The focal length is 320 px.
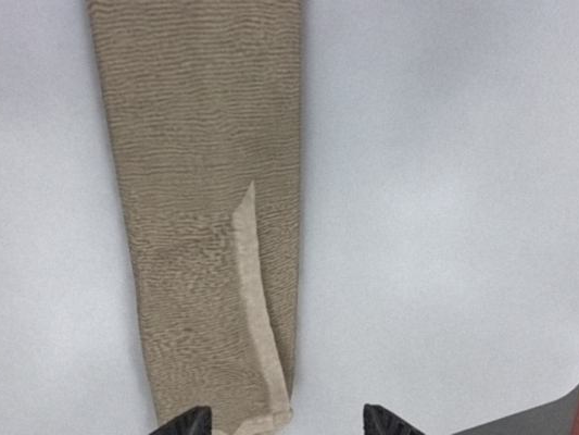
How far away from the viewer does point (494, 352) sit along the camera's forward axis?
26.5 centimetres

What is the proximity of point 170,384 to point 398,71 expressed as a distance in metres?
0.215

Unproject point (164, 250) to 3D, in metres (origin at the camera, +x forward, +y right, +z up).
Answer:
(0.163, -0.062, -0.017)

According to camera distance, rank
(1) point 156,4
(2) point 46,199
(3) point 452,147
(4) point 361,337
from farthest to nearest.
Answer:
(4) point 361,337 > (3) point 452,147 > (2) point 46,199 > (1) point 156,4

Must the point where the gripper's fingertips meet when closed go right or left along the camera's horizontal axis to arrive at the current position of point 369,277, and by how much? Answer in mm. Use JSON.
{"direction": "right", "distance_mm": 54}

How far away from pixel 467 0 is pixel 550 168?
0.128m

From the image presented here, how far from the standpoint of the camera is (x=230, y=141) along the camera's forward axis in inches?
5.80

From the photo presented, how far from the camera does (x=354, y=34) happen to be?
163mm

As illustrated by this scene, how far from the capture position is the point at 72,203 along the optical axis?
0.160 metres

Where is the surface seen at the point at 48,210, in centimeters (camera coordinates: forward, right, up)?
(15.9, -11.7, 0.4)

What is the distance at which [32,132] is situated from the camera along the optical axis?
0.147 metres

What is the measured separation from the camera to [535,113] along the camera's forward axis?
0.660ft

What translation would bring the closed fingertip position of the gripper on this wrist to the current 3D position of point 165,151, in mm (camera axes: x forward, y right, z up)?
(47, -55, 87)

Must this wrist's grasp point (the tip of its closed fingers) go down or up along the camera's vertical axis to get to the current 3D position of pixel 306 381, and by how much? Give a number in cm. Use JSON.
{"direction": "down", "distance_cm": 6.0}

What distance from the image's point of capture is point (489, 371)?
0.271m

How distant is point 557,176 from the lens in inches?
8.71

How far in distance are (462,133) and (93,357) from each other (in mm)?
256

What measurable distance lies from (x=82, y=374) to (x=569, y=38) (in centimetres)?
35.4

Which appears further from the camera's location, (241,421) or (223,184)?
(241,421)

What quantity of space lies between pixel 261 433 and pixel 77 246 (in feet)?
0.540

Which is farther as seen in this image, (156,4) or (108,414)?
(108,414)

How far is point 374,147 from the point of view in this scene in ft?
0.606

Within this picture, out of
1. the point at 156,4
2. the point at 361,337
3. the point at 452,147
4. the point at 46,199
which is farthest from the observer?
the point at 361,337

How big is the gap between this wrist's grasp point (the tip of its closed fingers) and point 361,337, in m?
0.141

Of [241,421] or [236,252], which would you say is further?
[241,421]

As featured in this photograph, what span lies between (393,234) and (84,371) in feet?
0.668

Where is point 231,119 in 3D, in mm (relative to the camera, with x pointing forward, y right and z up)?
(145, -26, 44)
